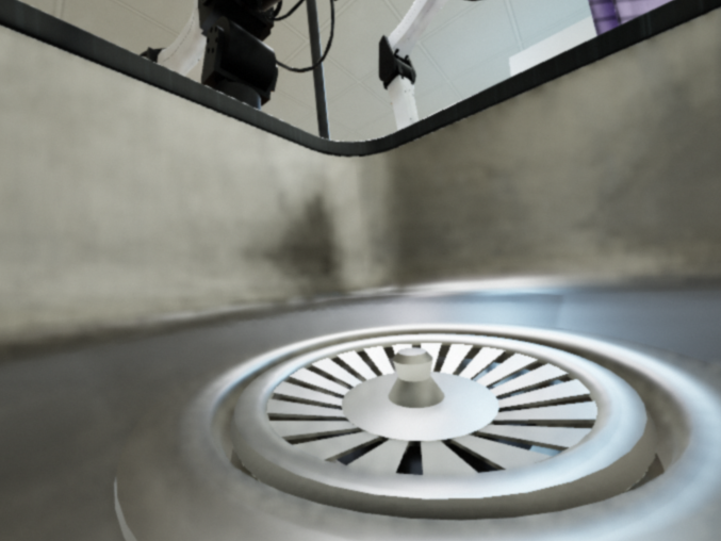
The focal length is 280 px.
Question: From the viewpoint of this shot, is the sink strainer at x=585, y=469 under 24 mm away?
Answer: No

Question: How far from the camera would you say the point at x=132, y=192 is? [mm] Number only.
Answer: 195

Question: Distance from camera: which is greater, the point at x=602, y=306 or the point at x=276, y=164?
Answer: point at x=276, y=164

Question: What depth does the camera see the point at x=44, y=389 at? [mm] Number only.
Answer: 82

